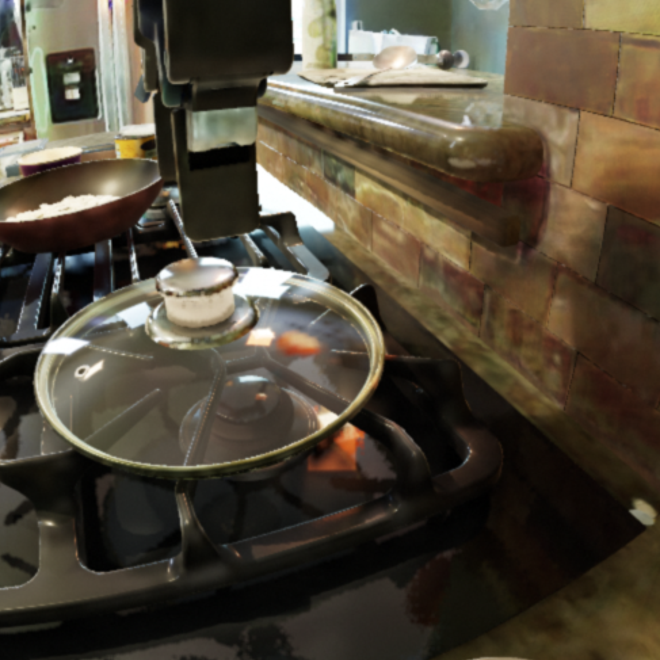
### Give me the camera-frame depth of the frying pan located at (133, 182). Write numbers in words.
five hundred thirty-eight millimetres

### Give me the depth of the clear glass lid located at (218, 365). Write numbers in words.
two hundred forty-two millimetres

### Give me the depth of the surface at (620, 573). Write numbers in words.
two hundred twenty-five millimetres

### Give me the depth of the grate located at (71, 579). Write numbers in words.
one hundred ninety-seven millimetres

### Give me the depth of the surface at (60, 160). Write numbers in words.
seven hundred thirty-eight millimetres

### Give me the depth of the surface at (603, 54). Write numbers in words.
two hundred thirty-nine millimetres

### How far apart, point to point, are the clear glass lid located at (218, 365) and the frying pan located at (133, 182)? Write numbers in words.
three hundred eighty millimetres

